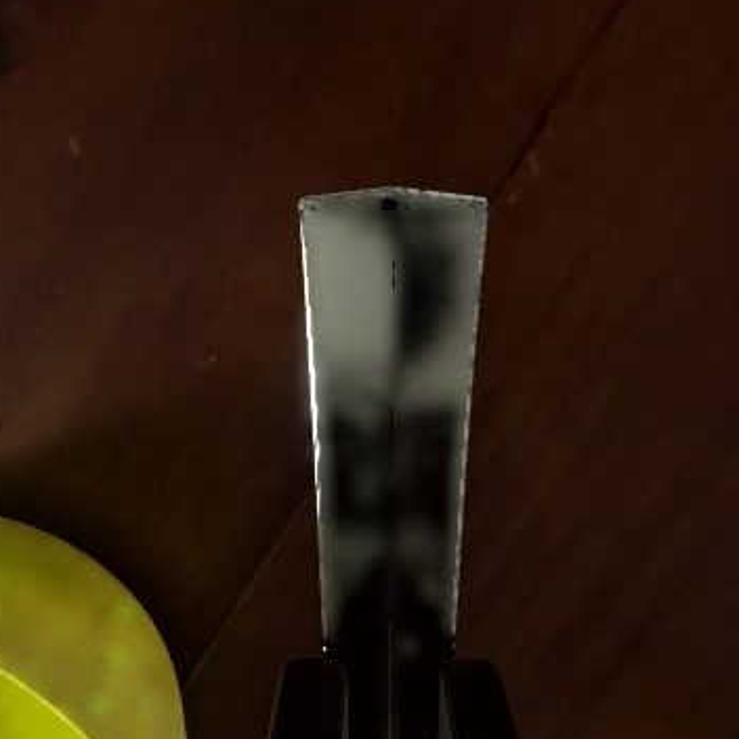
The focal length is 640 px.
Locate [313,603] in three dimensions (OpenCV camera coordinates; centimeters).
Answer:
(-1.2, 5.2, 14.5)

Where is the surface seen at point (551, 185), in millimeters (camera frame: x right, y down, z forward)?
(36, -36, 123)

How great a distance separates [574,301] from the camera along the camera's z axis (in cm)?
12.9

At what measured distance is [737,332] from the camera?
131 mm

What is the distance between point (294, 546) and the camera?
14.1cm

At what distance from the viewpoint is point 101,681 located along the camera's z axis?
103mm

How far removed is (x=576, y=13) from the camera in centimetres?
11.5

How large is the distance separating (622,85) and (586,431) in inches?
2.73

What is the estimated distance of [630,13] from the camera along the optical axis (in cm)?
11.5

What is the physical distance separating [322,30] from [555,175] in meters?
0.052

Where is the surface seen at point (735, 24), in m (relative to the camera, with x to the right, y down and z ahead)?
(0.068, -0.065, 0.116)

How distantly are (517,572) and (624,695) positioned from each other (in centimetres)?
4.3

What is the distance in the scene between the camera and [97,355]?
129mm

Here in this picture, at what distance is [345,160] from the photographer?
121 mm

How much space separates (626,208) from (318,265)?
0.288ft

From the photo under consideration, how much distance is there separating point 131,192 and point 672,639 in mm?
153

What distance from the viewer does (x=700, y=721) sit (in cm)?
15.6
